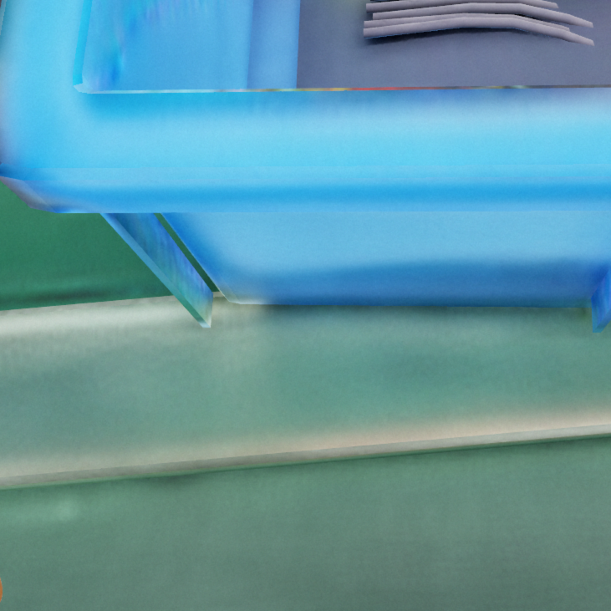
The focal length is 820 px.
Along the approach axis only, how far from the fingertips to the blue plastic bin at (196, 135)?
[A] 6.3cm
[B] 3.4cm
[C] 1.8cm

A

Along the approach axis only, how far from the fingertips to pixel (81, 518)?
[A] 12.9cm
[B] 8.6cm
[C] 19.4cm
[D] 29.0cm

A

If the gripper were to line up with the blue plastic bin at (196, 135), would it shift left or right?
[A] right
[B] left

B

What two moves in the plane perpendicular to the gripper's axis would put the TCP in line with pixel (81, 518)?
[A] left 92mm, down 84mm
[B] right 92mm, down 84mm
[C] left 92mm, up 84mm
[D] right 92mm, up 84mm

A

